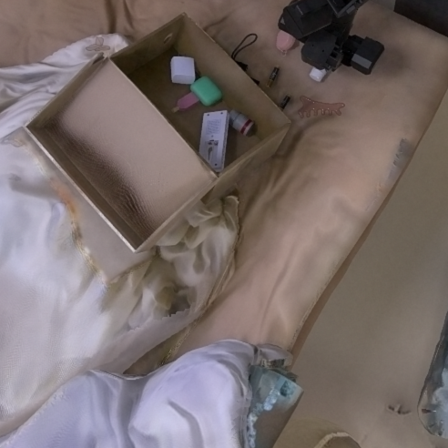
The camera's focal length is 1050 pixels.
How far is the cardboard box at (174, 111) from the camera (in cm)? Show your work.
Actual size ≈ 37.3 cm
Opposite edges: (81, 195), (233, 60)
Apparent size = √((233 − 81)² + (195 − 60)²) = 203 px
Distance from the camera = focal length × actual size / apparent size = 1050 × 37.3 / 203 = 192.9 cm
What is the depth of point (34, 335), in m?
1.734
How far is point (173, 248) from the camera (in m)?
1.823
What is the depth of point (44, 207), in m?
1.749
